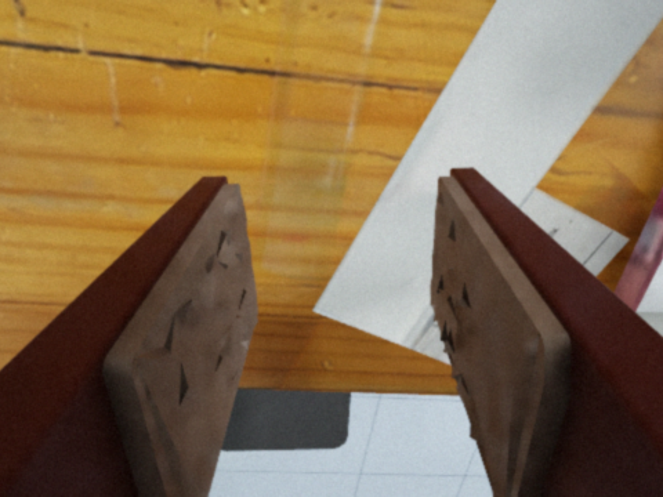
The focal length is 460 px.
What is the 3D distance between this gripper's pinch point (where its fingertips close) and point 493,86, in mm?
109

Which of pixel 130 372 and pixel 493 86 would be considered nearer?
pixel 130 372

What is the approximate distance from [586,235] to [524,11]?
0.291 feet

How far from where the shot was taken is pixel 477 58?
0.146m

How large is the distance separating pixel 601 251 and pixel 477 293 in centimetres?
16.6

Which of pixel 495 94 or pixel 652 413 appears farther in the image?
pixel 495 94

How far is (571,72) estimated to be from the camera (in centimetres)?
14.7

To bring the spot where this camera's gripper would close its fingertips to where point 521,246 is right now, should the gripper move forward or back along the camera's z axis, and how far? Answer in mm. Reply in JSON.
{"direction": "back", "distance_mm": 28}

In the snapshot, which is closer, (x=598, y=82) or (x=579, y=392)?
(x=579, y=392)

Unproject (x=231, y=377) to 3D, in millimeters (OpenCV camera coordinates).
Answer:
(-12, 16, 57)

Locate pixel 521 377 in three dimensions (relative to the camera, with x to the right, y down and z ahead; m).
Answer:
(0.015, 0.010, 0.035)

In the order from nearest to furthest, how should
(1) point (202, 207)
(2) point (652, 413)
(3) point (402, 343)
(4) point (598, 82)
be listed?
(2) point (652, 413) → (1) point (202, 207) → (4) point (598, 82) → (3) point (402, 343)

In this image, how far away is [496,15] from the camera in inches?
5.49

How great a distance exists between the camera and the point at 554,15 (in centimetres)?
13.9

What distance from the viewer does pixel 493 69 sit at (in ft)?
0.483

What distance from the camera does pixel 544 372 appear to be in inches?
1.25

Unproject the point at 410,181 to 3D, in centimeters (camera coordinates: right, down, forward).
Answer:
(2.9, -2.4, 16.6)

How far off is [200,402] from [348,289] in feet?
0.474

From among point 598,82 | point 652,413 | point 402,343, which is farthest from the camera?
point 402,343

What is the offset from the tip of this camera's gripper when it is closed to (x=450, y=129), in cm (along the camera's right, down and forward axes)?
(4.0, -4.1, 8.5)

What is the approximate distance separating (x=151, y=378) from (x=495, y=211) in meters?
0.038

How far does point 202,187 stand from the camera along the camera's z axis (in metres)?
0.063

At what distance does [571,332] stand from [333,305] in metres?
0.162

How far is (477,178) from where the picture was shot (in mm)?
61

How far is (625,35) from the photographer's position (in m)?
0.142

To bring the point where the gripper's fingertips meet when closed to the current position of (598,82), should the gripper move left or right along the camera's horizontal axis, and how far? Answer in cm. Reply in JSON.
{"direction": "right", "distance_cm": 8.8}

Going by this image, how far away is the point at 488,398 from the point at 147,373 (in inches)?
1.20
